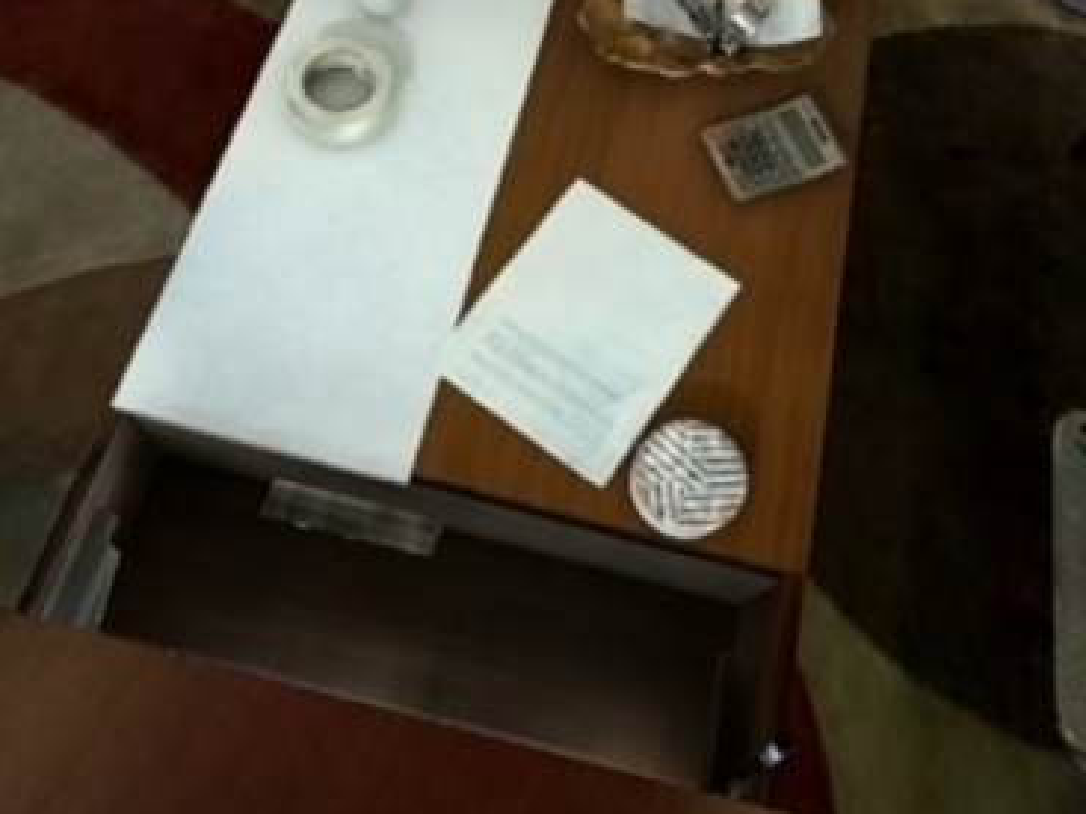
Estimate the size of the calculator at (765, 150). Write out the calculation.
Actual size ~ 14.2 cm
Edges: (719, 166), (831, 129)
Size in pixels = sqrt((831 - 719)**2 + (166 - 129)**2) = 118 px
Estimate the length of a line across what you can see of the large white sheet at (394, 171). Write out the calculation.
Actual size ~ 29.8 cm
Edges: (246, 105), (488, 214)
Size in pixels = sqrt((488 - 246)**2 + (214 - 105)**2) = 265 px
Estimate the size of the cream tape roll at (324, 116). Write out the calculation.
Actual size ~ 11.4 cm
Edges: (287, 90), (392, 90)
Size in pixels = 392 - 287 = 105 px
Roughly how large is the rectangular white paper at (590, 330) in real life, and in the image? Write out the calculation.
Actual size ~ 21.5 cm
Edges: (503, 269), (671, 387)
Size in pixels = sqrt((671 - 503)**2 + (387 - 269)**2) = 205 px
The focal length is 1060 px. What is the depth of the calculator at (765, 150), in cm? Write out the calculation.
Depth = focal length * actual size / size in pixels = 1060 * 14.2 / 118 = 127.6 cm
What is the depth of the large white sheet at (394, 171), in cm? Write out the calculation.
Depth = focal length * actual size / size in pixels = 1060 * 29.8 / 265 = 119.2 cm
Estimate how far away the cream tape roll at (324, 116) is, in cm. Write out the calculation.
Depth = focal length * actual size / size in pixels = 1060 * 11.4 / 105 = 115.1 cm
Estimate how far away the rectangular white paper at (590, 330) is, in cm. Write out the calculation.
Depth = focal length * actual size / size in pixels = 1060 * 21.5 / 205 = 111.2 cm
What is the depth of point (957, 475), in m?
1.53
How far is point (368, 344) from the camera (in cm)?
107.8
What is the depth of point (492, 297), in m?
1.12
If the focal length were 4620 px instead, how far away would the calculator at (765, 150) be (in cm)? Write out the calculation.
Depth = focal length * actual size / size in pixels = 4620 * 14.2 / 118 = 556.0 cm
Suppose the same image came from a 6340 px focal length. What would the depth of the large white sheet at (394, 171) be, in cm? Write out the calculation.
Depth = focal length * actual size / size in pixels = 6340 * 29.8 / 265 = 713.0 cm
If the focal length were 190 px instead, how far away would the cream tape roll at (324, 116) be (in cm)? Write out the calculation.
Depth = focal length * actual size / size in pixels = 190 * 11.4 / 105 = 20.6 cm
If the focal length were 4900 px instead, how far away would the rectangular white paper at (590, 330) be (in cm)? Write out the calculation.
Depth = focal length * actual size / size in pixels = 4900 * 21.5 / 205 = 513.9 cm
